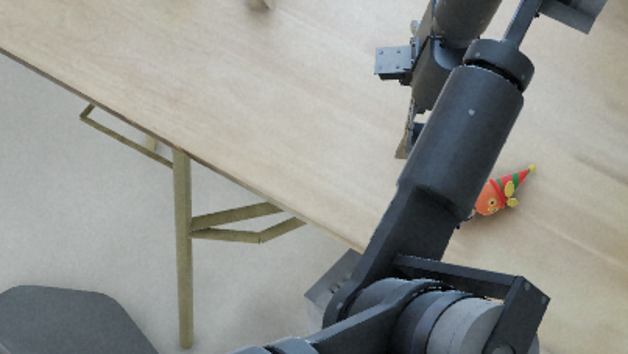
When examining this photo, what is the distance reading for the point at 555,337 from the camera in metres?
1.381

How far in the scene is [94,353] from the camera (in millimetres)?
2124

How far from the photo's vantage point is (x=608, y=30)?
1500 mm

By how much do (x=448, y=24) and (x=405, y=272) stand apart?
10.47 inches

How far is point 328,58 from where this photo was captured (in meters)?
1.504

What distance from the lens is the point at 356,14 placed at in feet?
4.993

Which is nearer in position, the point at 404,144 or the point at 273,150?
the point at 404,144

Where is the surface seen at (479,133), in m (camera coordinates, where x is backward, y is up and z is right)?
(-1.029, 0.032, 0.120)

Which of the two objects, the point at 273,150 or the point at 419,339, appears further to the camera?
the point at 273,150

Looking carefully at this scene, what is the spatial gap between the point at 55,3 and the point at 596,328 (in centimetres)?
67.3

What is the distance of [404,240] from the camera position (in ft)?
3.339

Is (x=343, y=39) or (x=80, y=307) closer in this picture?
(x=343, y=39)

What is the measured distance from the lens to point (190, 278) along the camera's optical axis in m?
1.972

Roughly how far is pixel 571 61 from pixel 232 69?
35.5 centimetres

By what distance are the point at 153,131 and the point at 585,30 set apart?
1.810 ft

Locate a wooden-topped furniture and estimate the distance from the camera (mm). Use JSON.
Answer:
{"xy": [183, 236], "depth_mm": 1856}

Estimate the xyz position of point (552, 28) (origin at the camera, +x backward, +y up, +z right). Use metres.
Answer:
(-1.504, 0.156, 0.251)

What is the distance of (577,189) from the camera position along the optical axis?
143.7 cm
